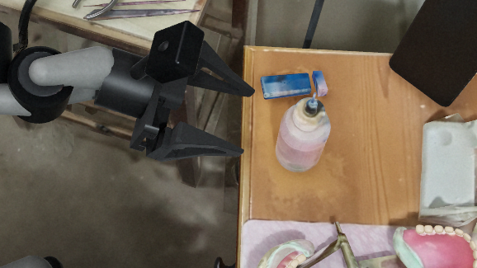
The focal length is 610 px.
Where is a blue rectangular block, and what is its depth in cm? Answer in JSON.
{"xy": [299, 83], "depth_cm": 65.4}
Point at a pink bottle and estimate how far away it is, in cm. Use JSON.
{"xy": [301, 150], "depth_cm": 56.6}
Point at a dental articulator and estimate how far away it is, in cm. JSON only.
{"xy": [417, 253], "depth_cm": 52.6}
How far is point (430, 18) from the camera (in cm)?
58.2
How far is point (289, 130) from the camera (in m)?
0.558
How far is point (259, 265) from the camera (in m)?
0.531
